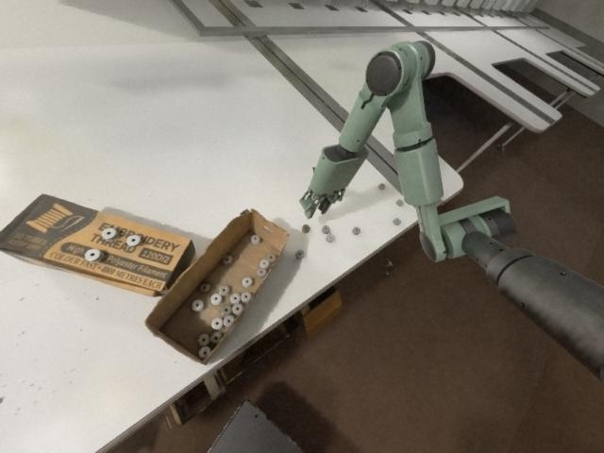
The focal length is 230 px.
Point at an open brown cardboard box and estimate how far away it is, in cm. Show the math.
Pixel: (162, 324)
Edges: (192, 264), (249, 304)
Span in pixels = √((249 − 192)² + (304 − 264)²) = 70 px
Real span ≈ 13.3 cm
Distance = focal length × real span / span in pixels = 230 × 13.3 / 70 = 43.7 cm
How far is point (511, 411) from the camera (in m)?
1.36
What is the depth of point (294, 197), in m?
0.70
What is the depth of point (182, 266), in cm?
44.1
